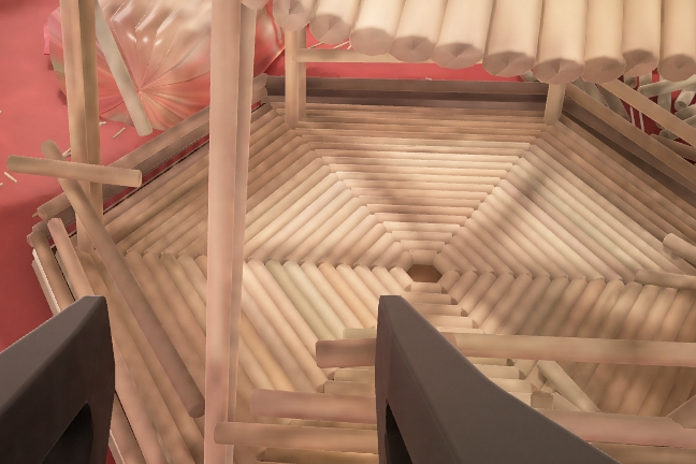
How much approach distance remains between the fingertips and the spot at pixel (x=636, y=396)?
(A) 4 cm
(B) 2 cm
(C) 8 cm
C
Give the lateral move that would center the gripper on the spot at pixel (x=636, y=396).
(A) 9 cm left
(B) 9 cm right
B
For alignment with the spot at pixel (x=493, y=164), is a rightward move of the end effector required?
(A) Yes
(B) No
A
How far is the spot at pixel (x=493, y=164) from me, looking through this camera?
(A) 23 cm
(B) 33 cm
(C) 72 cm
(D) 49 cm
B
